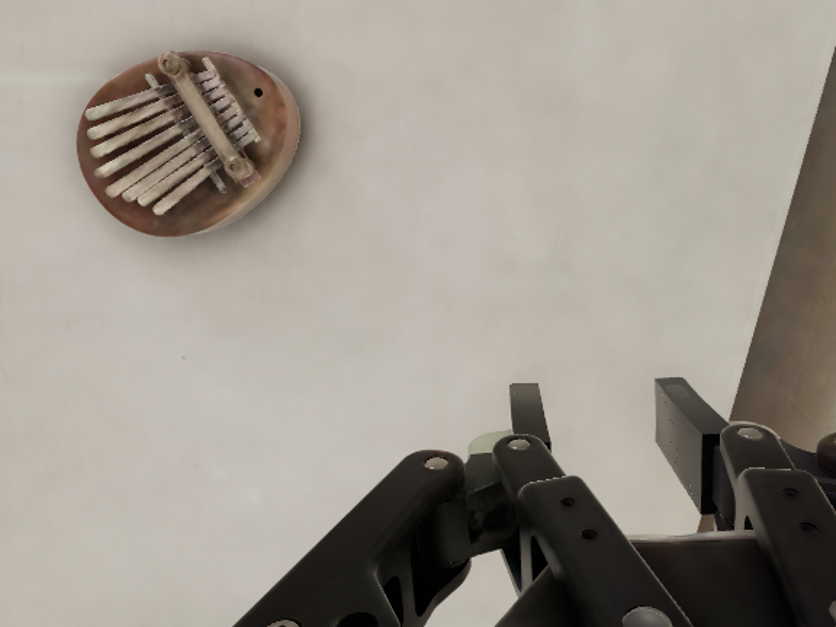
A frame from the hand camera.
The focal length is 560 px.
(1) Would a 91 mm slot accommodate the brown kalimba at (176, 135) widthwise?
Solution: Yes.
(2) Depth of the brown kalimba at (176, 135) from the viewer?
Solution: 0.172 m.
